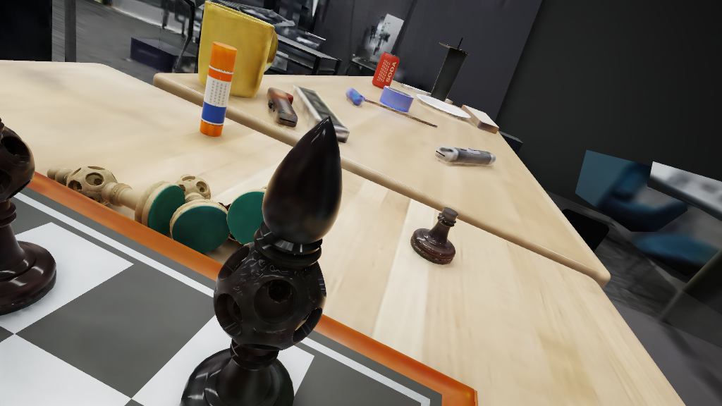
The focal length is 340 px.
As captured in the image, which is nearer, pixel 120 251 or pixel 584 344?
pixel 120 251

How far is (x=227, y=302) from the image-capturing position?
0.08 m

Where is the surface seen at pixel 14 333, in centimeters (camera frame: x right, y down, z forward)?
(-9.9, 3.7, 9.6)

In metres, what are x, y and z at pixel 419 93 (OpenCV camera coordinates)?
(0.281, -0.523, 1.612)

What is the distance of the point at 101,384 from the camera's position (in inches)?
3.66

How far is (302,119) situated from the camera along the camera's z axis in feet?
1.56

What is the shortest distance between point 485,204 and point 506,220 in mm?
37

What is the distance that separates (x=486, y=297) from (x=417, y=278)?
54mm

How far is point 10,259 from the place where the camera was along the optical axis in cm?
10.1

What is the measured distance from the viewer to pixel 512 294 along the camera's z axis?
25.7cm

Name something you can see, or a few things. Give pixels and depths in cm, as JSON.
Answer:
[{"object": "glue stick", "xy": [219, 82], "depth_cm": 29.5}, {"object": "red can", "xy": [391, 63], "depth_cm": 114.9}]

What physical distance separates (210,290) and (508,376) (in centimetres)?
15.7

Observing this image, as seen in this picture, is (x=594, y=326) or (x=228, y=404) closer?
(x=228, y=404)

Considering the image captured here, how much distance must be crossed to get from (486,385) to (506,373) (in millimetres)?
19

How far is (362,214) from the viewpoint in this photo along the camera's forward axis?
286 millimetres

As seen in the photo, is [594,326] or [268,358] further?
[594,326]

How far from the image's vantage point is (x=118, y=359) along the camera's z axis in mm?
100

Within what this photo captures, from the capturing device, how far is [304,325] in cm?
8.0
